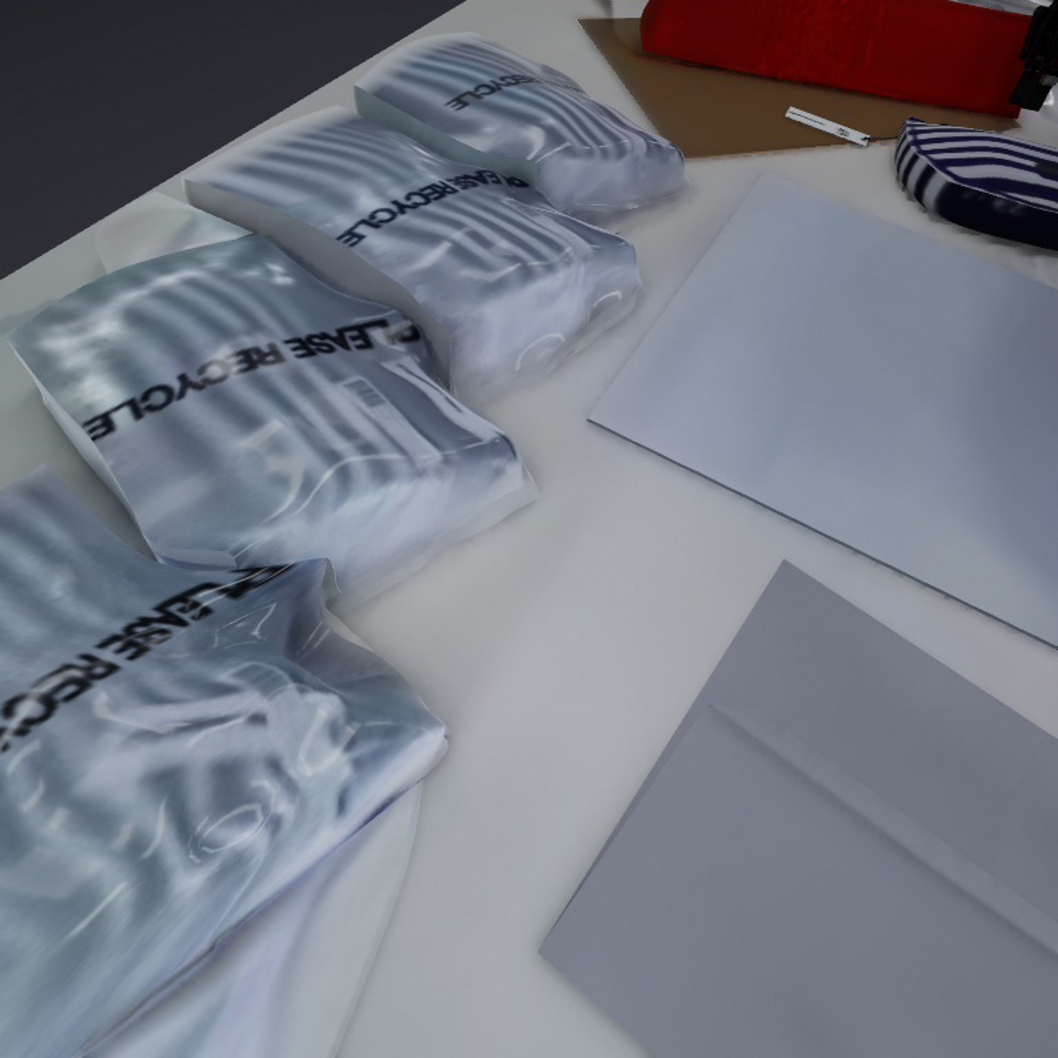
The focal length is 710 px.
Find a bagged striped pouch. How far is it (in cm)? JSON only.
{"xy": [273, 458], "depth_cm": 46.2}
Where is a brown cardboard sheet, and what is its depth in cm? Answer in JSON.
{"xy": [667, 91], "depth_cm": 93.6}
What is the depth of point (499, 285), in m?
0.59
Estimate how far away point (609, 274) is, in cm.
66.3
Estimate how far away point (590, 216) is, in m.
0.73
